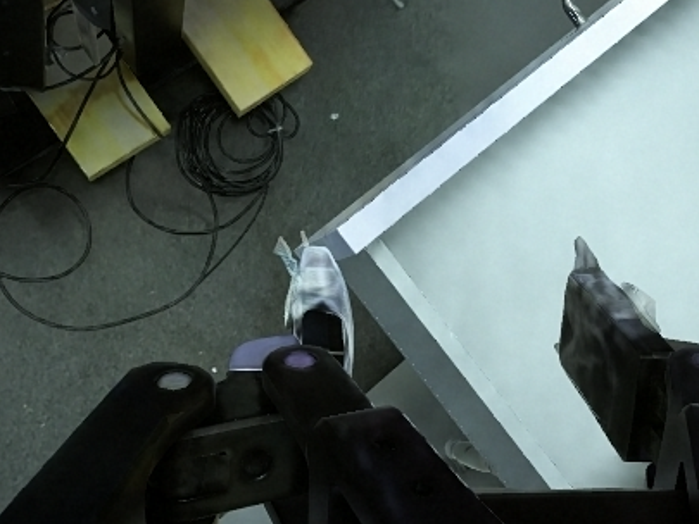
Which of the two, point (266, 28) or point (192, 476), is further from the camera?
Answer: point (266, 28)
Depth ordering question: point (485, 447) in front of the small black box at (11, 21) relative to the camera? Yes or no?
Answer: Yes
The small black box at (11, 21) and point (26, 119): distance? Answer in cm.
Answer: 14.8
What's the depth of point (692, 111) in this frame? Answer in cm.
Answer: 61.1
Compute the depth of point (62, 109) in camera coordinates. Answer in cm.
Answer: 111.6
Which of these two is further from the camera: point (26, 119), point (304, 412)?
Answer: point (26, 119)
